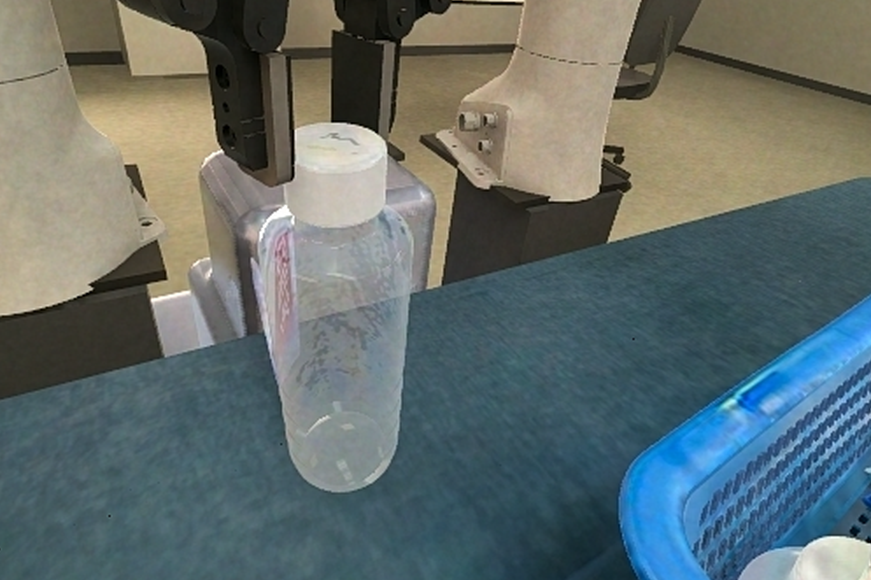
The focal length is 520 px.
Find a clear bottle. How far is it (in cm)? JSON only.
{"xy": [346, 328], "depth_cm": 17.4}
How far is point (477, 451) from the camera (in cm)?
28.5
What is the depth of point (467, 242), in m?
0.659
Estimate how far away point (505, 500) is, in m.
0.262
